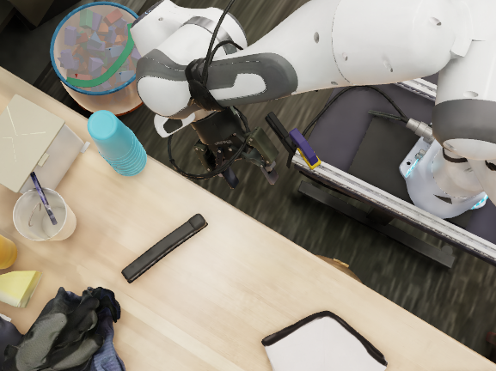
Could you tell me the width of the whitish plastic cup at (x=40, y=212)?
[a] 0.9 ft [b] 0.1 ft [c] 0.2 ft [d] 0.4 ft
d
Compute the depth of the light blue cup at (x=113, y=133) in camera coordinates.
[a] 0.5 ft [b] 1.8 ft [c] 0.9 ft [d] 3.6 ft
d
Depth of the whitish plastic cup at (x=40, y=212) from the viewer?
[a] 2.0 ft [b] 4.2 ft
b
Compute the depth of the white cloth at (x=315, y=354) in camera coordinates.
[a] 4.0 ft [b] 5.8 ft
a
